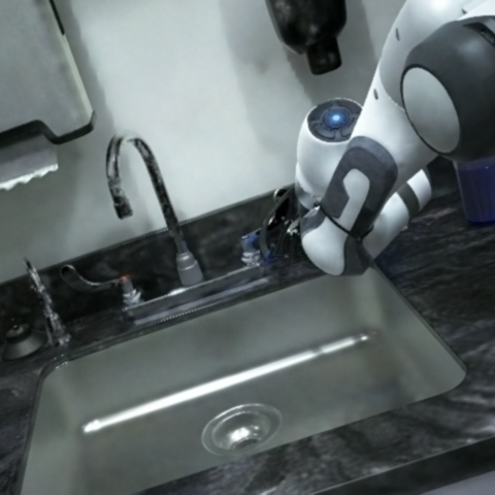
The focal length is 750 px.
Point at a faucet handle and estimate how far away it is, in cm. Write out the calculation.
Position in the image: (68, 270)
Edges: (61, 275), (132, 288)
Size in the image = √((132 − 61)² + (288 − 275)²) = 72 px
True size ≈ 12.0 cm
Distance = focal length × true size ÷ size in the image = 750 × 12.0 ÷ 72 = 125.0 cm
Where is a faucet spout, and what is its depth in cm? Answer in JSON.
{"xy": [114, 145], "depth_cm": 103.6}
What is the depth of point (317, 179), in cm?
97.3
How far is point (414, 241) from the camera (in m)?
1.13
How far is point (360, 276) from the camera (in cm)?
115.4
